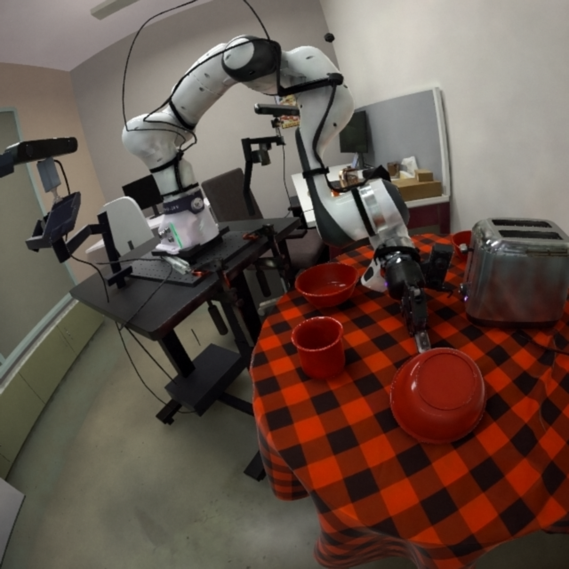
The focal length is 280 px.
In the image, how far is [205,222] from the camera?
0.742 meters

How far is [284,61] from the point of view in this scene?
405mm

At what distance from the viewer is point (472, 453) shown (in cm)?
28.0

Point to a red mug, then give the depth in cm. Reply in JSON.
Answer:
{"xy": [321, 345], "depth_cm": 54.7}

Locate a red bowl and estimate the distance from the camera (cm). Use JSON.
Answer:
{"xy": [436, 383], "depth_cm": 33.2}

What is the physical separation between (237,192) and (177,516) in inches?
72.60

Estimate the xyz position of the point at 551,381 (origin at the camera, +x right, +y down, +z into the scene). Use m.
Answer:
(0.457, 0.167, 0.306)

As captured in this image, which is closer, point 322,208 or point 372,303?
point 322,208

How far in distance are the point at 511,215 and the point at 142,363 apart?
2.351 meters

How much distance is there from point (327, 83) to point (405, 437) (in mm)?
574

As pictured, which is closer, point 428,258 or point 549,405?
point 549,405

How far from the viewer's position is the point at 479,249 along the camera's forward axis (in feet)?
1.396

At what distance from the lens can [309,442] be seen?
1.247 ft

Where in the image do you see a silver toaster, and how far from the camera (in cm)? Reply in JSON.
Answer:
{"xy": [534, 287], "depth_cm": 37.2}

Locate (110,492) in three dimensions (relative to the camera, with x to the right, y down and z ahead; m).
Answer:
(-0.871, 1.044, 0.946)

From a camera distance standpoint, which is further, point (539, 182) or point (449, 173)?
point (449, 173)

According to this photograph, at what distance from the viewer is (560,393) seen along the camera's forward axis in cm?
28.0

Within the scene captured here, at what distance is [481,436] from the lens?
11.61 inches

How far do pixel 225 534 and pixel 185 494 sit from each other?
27.6cm

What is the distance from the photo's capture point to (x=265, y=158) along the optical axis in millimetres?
964
